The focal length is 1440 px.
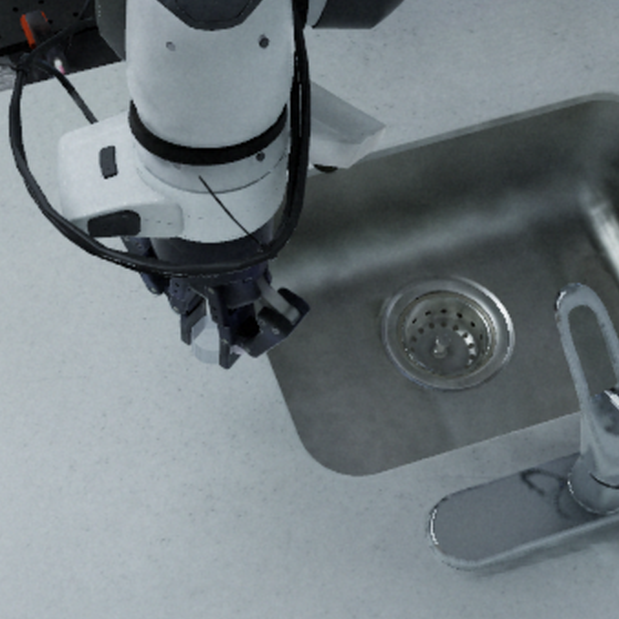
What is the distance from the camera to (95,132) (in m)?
0.82

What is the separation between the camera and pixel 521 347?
1.27 metres

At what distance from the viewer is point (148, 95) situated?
28.62 inches

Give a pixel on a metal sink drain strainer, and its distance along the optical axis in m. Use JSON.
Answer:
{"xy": [448, 349], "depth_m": 1.299}

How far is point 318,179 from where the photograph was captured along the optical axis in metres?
1.19

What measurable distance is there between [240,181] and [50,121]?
17.49 inches

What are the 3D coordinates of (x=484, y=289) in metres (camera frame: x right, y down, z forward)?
(0.156, -0.018, 1.295)

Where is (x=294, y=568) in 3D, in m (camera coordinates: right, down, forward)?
(-0.010, 0.181, 0.998)

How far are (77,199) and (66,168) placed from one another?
0.078ft

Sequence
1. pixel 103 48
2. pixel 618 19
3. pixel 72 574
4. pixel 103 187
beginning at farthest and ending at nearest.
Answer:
1. pixel 103 48
2. pixel 618 19
3. pixel 72 574
4. pixel 103 187

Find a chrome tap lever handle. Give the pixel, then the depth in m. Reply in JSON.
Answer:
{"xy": [618, 437], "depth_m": 0.951}

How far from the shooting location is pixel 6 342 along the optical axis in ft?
3.51

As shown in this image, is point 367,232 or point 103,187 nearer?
point 103,187

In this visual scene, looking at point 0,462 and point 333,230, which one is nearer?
point 0,462

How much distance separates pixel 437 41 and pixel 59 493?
511 millimetres

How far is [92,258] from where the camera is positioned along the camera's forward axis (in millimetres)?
1111

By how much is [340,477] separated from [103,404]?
183 mm

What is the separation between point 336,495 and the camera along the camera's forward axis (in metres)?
1.03

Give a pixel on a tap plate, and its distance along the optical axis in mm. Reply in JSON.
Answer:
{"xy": [524, 526], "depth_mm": 1008}

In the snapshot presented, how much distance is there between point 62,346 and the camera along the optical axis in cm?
107.2
